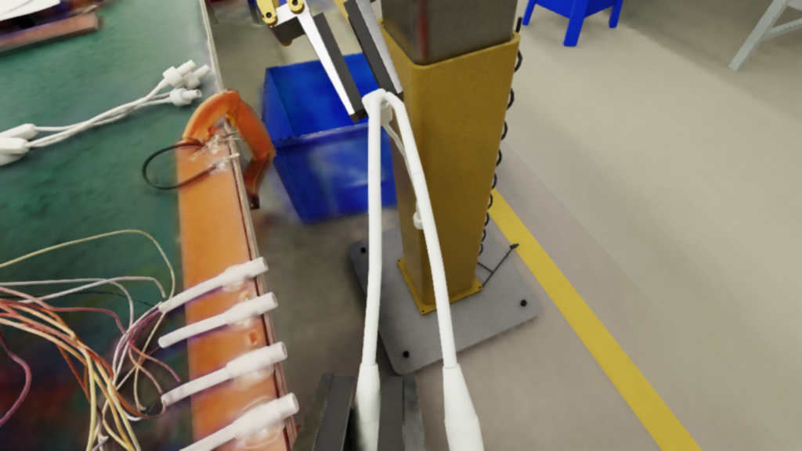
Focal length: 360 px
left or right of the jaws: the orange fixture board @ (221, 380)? left
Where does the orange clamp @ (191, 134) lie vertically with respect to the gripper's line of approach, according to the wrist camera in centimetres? 8.6 centimeters up
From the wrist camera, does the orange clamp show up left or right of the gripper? left
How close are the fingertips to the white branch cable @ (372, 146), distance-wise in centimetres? ~9.7 centimeters
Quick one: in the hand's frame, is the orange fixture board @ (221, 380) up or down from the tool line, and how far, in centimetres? 6.5 centimeters down
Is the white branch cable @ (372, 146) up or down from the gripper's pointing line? up
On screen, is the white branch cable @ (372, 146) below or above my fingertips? above
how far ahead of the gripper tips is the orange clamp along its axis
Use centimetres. ~28.7 centimeters
